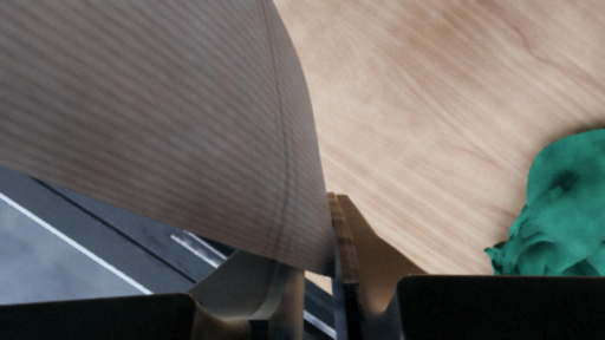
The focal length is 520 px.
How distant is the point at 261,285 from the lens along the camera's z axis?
0.085 meters

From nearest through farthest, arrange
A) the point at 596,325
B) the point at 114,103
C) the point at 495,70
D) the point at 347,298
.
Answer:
1. the point at 596,325
2. the point at 114,103
3. the point at 347,298
4. the point at 495,70

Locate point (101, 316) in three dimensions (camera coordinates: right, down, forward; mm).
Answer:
(-15, 11, 38)

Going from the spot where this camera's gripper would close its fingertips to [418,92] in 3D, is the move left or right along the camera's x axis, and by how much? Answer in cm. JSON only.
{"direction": "right", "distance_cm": 6.1}

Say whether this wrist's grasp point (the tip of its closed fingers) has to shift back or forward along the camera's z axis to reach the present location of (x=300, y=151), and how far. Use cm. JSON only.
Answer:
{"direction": "back", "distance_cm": 5.3}

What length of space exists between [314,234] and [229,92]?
0.036m

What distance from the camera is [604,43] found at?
238mm

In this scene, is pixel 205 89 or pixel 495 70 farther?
pixel 495 70

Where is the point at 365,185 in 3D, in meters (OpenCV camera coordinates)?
(0.041, 0.010, 0.341)

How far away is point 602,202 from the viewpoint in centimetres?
26.7

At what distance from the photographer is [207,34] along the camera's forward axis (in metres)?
0.070

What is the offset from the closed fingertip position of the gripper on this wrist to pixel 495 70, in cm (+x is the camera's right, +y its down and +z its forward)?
(9.5, -5.7, 11.6)

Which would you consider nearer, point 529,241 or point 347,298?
point 347,298

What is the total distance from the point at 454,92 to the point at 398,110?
0.033 metres

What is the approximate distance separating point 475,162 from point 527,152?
0.093 feet

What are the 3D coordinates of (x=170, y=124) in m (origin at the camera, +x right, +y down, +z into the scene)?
(-0.016, -0.005, 0.062)

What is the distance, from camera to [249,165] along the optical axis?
7.4cm

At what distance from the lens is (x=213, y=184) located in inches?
2.68

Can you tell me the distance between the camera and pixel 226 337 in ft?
0.160

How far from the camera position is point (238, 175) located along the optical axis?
72 mm

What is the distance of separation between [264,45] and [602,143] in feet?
0.765

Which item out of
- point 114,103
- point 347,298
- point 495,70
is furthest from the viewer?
point 495,70

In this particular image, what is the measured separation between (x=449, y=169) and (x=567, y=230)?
0.071m

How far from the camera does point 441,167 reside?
31.1 cm

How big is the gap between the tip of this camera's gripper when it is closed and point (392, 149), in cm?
17.7

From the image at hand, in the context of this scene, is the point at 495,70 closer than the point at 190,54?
No
